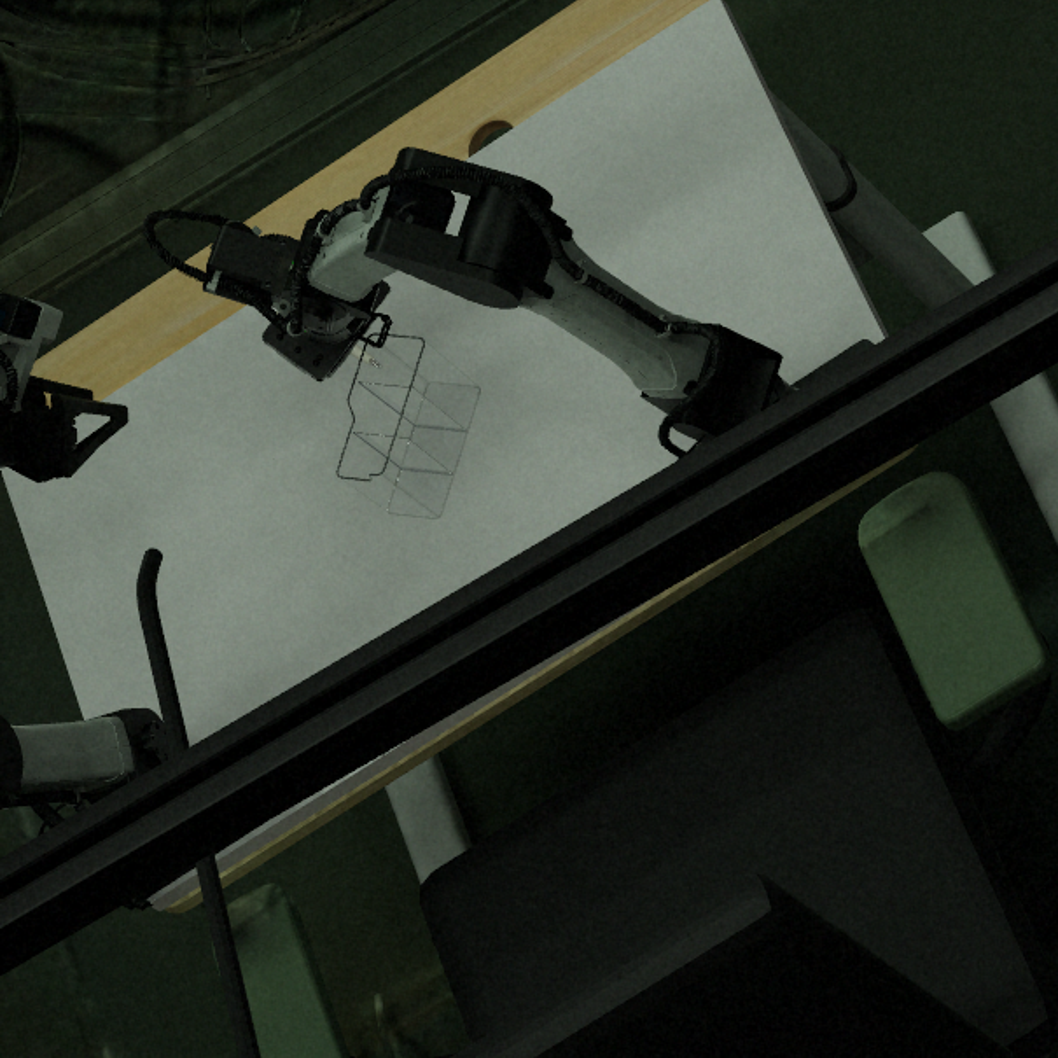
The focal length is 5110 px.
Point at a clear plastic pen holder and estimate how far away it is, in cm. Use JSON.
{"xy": [396, 464], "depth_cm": 434.0}
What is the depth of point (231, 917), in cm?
444.2
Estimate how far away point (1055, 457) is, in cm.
486.2
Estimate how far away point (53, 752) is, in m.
4.153
